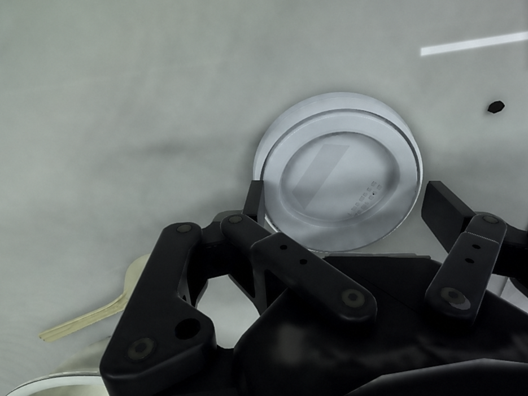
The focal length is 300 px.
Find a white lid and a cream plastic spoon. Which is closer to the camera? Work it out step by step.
White lid: at (311, 157), depth ≈ 15.8 cm
Cream plastic spoon: at (67, 326), depth ≈ 22.6 cm
Depths: 15.8 < 22.6
Answer: white lid
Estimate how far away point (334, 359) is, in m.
0.065
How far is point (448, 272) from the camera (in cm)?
8.2
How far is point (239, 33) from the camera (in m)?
0.141
